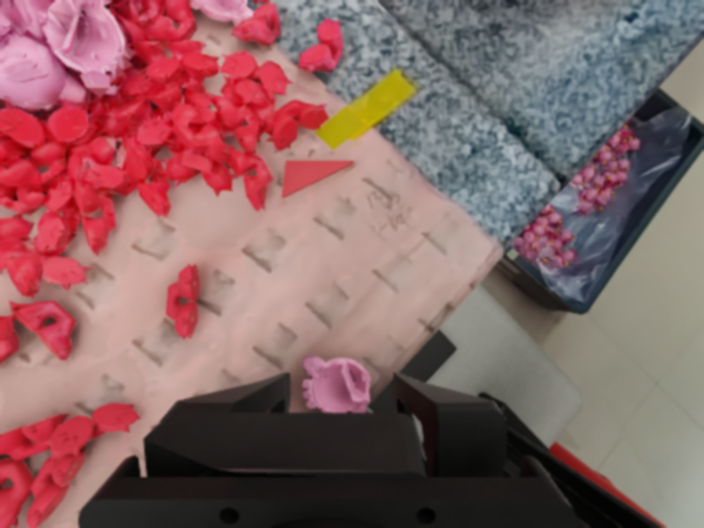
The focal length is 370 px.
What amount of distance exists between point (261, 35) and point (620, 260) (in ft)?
3.137

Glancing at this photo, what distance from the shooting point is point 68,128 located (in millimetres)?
163

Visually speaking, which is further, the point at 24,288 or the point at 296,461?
the point at 24,288

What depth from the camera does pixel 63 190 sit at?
16.6 centimetres

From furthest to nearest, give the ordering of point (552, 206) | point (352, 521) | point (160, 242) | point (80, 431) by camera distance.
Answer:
point (552, 206)
point (160, 242)
point (80, 431)
point (352, 521)

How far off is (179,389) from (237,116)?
13.6cm

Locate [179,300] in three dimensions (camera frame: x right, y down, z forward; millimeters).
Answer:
(-84, 18, 177)

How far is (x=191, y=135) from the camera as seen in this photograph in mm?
166

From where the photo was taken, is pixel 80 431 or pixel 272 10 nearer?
pixel 80 431

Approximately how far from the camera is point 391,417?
0.322ft

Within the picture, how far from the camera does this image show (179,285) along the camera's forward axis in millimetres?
169

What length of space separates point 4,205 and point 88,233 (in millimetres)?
44

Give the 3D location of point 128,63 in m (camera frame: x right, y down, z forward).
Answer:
(-0.099, -0.089, 0.163)

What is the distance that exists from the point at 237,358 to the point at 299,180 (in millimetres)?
94

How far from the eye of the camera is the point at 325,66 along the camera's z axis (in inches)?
7.61

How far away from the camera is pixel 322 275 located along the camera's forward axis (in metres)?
0.188

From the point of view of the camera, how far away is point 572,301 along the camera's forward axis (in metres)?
0.833
